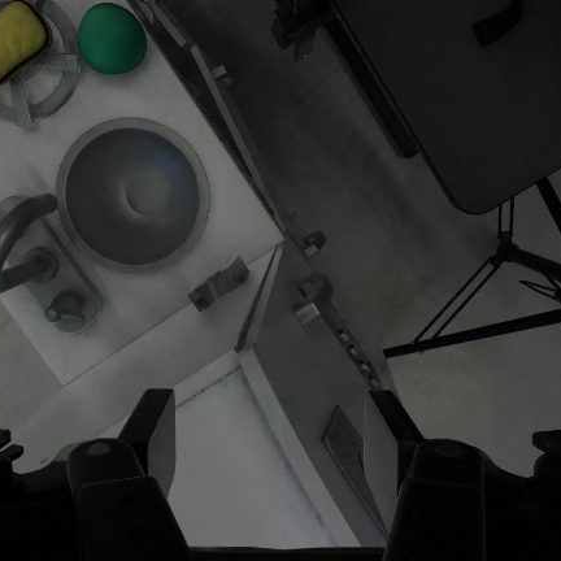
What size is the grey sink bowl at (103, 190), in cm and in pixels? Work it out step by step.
True size ≈ 16.6 cm
Opposite edges: (76, 139), (189, 251)
Apparent size = √((189 − 76)² + (251 − 139)²) = 159 px
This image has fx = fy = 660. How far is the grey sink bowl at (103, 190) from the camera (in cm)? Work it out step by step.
Depth = focal length × true size ÷ apparent size = 660 × 16.6 ÷ 159 = 68.9 cm
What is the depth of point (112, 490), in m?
0.09
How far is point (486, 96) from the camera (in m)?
0.41
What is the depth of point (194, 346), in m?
0.41
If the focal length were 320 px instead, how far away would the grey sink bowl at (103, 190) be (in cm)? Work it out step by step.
Depth = focal length × true size ÷ apparent size = 320 × 16.6 ÷ 159 = 33.4 cm
